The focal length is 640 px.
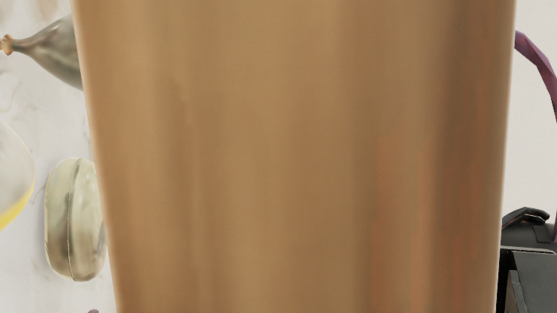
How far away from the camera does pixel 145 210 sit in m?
0.065

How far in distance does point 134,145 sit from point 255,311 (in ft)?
0.067

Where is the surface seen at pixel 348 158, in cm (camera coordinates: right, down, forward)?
(0.6, 0.0, 5.8)

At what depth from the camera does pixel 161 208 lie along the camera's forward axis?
0.064 metres

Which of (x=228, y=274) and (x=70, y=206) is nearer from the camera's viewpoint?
(x=228, y=274)

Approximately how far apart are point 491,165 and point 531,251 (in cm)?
17.8

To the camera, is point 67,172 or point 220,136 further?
point 67,172

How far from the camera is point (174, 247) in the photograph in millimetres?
65

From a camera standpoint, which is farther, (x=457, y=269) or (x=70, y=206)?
(x=70, y=206)

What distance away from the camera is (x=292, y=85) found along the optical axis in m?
0.057

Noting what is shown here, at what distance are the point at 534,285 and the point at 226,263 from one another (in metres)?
0.164

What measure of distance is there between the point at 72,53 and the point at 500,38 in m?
0.543

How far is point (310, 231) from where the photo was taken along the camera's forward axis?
61mm

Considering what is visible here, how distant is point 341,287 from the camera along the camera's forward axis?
0.203 feet

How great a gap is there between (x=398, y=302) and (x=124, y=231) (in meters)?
0.029

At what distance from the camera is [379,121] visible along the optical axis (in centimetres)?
5.7

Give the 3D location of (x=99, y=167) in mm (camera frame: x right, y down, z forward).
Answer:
(-19, 1, 69)

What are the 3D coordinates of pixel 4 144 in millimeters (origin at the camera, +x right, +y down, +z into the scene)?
(-42, -2, 99)

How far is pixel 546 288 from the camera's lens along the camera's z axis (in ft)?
0.655

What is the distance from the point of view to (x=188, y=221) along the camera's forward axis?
0.063 meters
